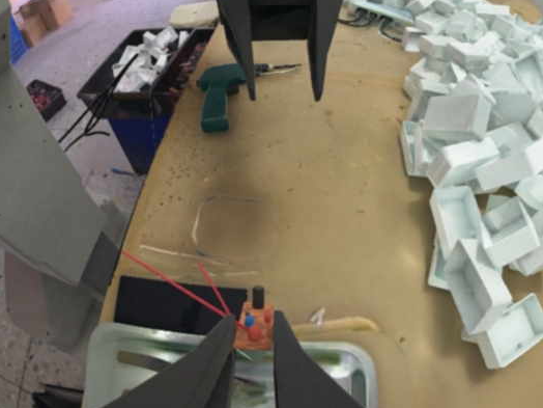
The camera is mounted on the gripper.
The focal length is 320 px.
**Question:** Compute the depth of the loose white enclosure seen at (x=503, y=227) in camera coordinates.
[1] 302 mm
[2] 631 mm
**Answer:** [1] 302 mm

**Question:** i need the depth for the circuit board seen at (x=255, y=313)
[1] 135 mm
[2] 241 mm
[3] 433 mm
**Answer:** [1] 135 mm

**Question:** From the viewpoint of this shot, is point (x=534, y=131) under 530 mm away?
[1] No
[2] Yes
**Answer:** [2] Yes

